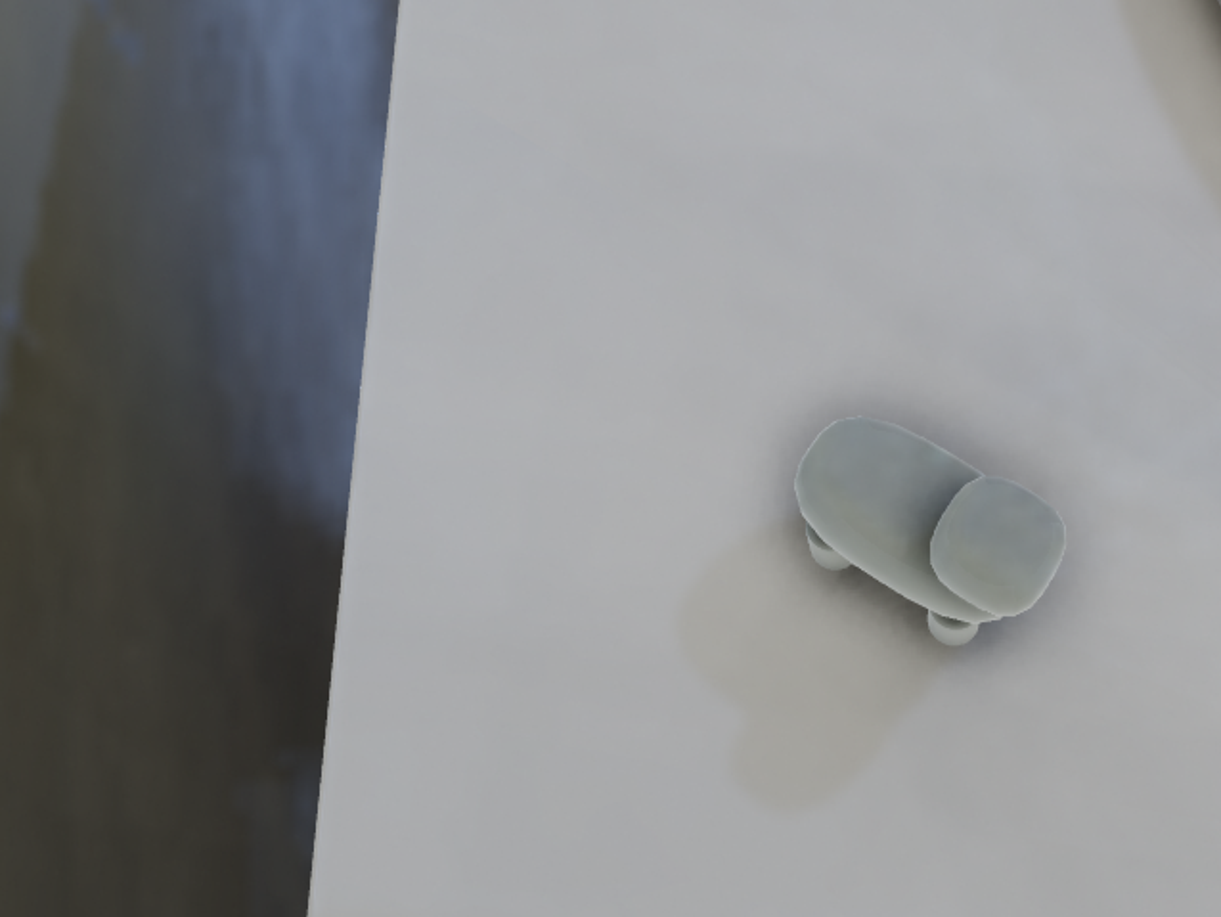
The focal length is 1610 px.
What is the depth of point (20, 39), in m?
0.528
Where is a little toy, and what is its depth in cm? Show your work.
Location: (900, 475)
Edge pixels: (885, 583), (963, 461)
Size in pixels = √((963 - 885)² + (583 - 461)²) = 145 px
Real size ≈ 2.2 cm
Distance from the camera = focal length · real size / size in pixels = 1610 · 2.2 / 145 = 24.4 cm
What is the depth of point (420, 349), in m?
0.289
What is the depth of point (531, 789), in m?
0.257
